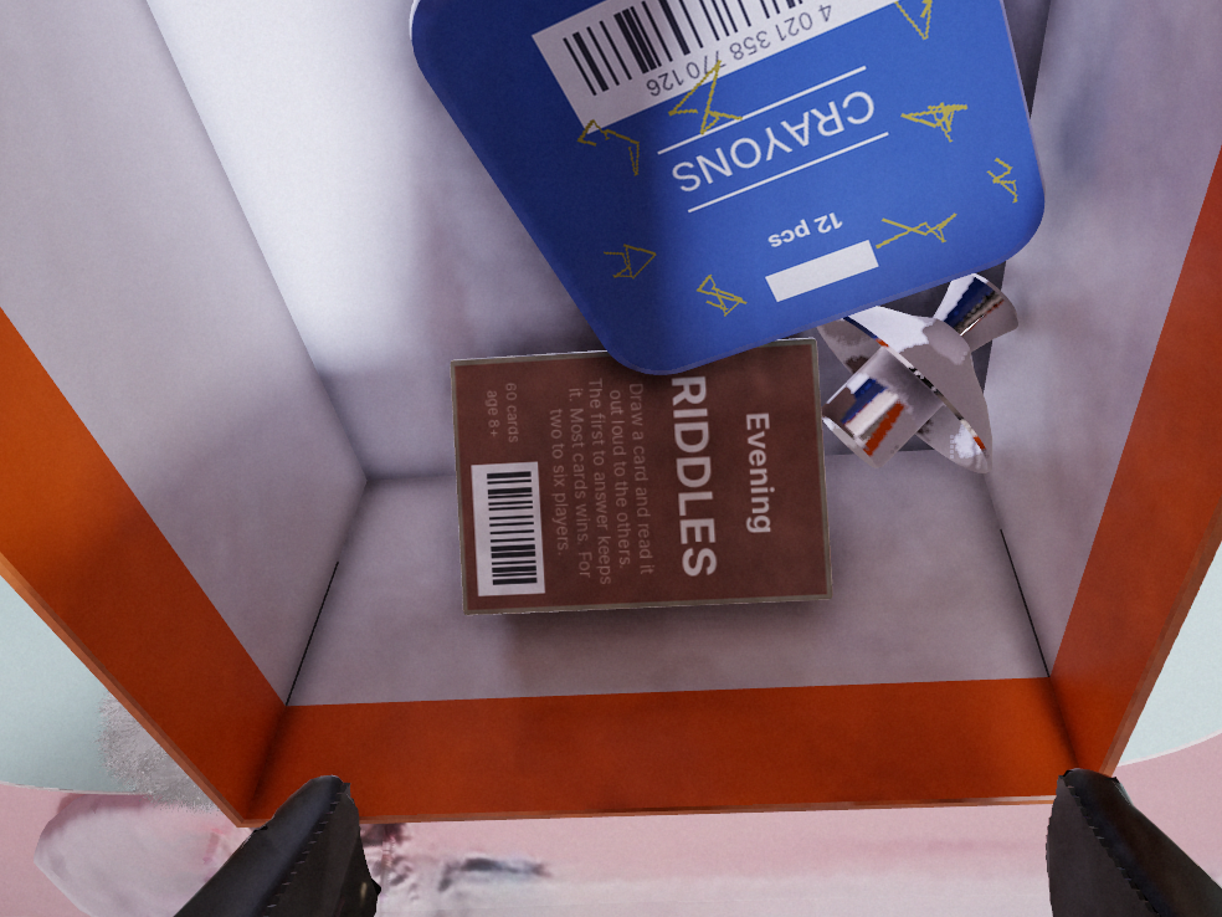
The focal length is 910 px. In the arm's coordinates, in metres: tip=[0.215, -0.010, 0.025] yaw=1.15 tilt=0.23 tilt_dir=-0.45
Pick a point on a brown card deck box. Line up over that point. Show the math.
Brown card deck box: pixel (549, 434)
Where the gripper would land: (698, 413)
Offset right in the image ≈ -0.023 m
Offset up in the image ≈ -0.003 m
Image right, in the arm's axes = (cos(yaw), sin(yaw)) = (cos(1.15), sin(1.15)) = (0.408, 0.913)
Image up, in the arm's axes = (-sin(yaw), cos(yaw)) = (-0.913, 0.408)
Move = offset right * image right + offset up * image up = -0.023 * (0.408, 0.913) + (-0.003) * (-0.913, 0.408) = (-0.007, -0.022) m
Target = tip + move = (0.215, -0.010) + (-0.007, -0.022) = (0.208, -0.032) m
Length of the move = sqrt((-0.007)^2 + (-0.022)^2) = 0.023 m
Already lined up (within 0.02 m)? 0.023 >= 0.02, so no
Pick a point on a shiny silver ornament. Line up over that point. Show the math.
Shiny silver ornament: pixel (883, 406)
Where the gripper would land: (698, 413)
Offset right in the image ≈ 0.028 m
Offset up in the image ≈ -0.002 m
Image right, in the arm's axes = (cos(yaw), sin(yaw)) = (cos(1.15), sin(1.15)) = (0.408, 0.913)
Image up, in the arm's axes = (-sin(yaw), cos(yaw)) = (-0.913, 0.408)
Move = offset right * image right + offset up * image up = 0.028 * (0.408, 0.913) + (-0.002) * (-0.913, 0.408) = (0.013, 0.025) m
Target = tip + move = (0.215, -0.010) + (0.013, 0.025) = (0.228, 0.015) m
Length of the move = sqrt(0.013^2 + 0.025^2) = 0.028 m
Already lined up (within 0.02 m)? 0.028 >= 0.02, so no
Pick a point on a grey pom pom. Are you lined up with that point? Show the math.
Grey pom pom: pixel (143, 762)
Where the gripper would land: (698, 413)
Offset right in the image ≈ -0.116 m
Offset up in the image ≈ -0.088 m
Image right, in the arm's axes = (cos(yaw), sin(yaw)) = (cos(1.15), sin(1.15)) = (0.408, 0.913)
Image up, in the arm's axes = (-sin(yaw), cos(yaw)) = (-0.913, 0.408)
Move = offset right * image right + offset up * image up = -0.116 * (0.408, 0.913) + (-0.088) * (-0.913, 0.408) = (0.033, -0.142) m
Target = tip + move = (0.215, -0.010) + (0.033, -0.142) = (0.248, -0.152) m
Length of the move = sqrt(0.033^2 + (-0.142)^2) = 0.146 m
Lined up (within 0.02 m)? 0.146 >= 0.02, so no
